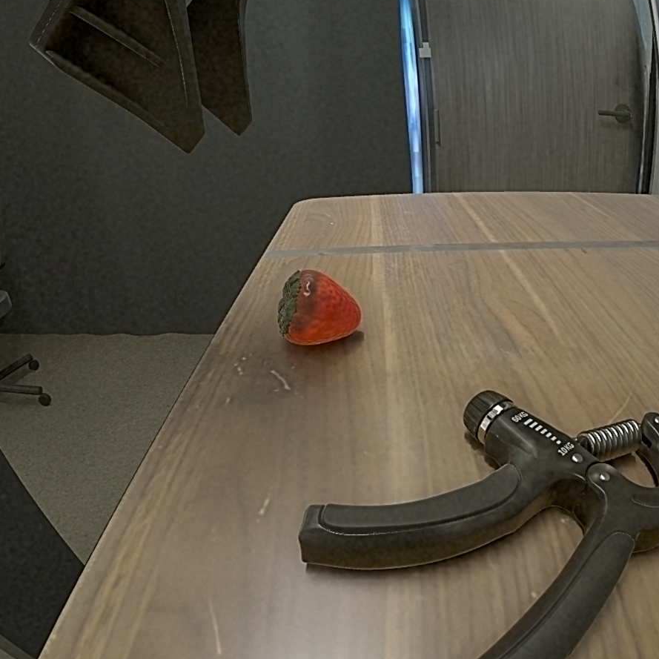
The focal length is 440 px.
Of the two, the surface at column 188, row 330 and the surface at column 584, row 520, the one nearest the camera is the surface at column 584, row 520.
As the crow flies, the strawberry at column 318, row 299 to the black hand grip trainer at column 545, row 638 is 0.2 m.
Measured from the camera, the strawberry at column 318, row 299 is 0.2 m away.
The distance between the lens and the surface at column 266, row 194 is 1.7 m.
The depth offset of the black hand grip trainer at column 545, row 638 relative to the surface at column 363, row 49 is -1.3 m.
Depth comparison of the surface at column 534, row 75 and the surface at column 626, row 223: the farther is the surface at column 534, row 75.
